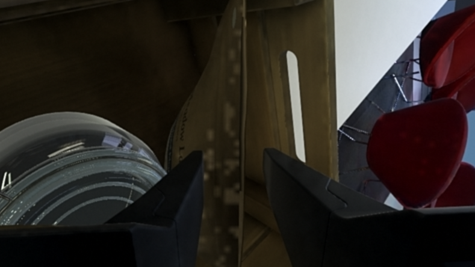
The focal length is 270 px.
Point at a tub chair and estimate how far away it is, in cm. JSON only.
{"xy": [431, 148], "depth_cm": 145.7}
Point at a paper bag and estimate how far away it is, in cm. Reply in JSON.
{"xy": [222, 111], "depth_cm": 12.0}
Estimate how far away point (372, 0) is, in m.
0.489
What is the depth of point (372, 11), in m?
0.496
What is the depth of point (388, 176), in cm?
168.6
